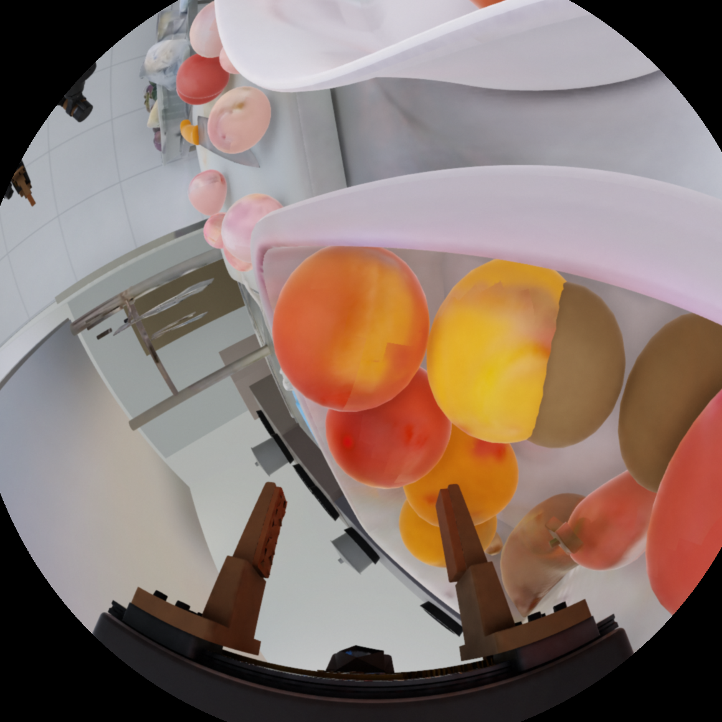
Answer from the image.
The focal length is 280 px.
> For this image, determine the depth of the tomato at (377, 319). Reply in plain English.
About 2.7 inches from the camera.
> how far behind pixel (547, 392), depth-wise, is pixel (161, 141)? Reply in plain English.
Roughly 22.3 inches.
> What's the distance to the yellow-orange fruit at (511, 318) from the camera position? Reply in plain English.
Around 2.4 inches.
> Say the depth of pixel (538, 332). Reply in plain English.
Pixel (538, 332) sits about 2.3 inches away.
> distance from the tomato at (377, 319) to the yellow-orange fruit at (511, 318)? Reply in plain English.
Just about 1.3 inches.
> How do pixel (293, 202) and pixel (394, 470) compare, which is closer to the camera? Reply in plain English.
Pixel (394, 470) is nearer.
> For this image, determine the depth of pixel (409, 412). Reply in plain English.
3.7 inches or so.
